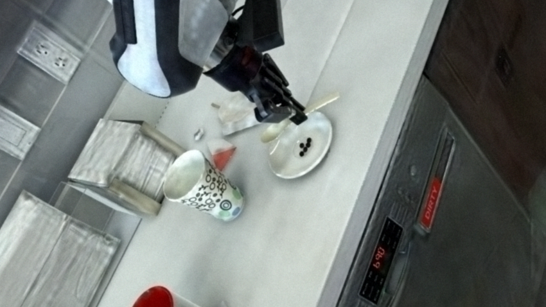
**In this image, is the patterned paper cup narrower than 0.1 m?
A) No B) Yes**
B) Yes

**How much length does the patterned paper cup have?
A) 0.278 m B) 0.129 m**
B) 0.129 m

